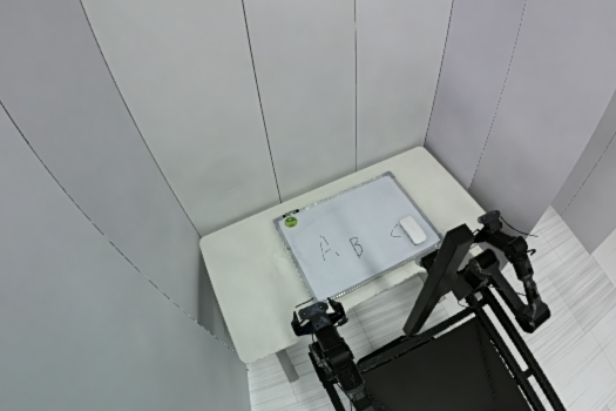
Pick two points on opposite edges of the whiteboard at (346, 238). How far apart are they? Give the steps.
Real span ≈ 58.5 cm
Endpoints: (294, 264), (416, 204)
Span in the image = sqrt((416 - 294)^2 + (264 - 204)^2) = 136 px
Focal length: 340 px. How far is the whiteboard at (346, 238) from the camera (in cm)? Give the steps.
Depth = focal length * real span / span in the image = 340 * 58.5 / 136 = 146.2 cm
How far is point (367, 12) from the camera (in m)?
1.026
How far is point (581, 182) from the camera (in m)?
1.959
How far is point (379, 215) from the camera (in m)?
1.429
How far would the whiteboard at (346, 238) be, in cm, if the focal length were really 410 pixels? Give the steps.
Depth = focal length * real span / span in the image = 410 * 58.5 / 136 = 176.4 cm
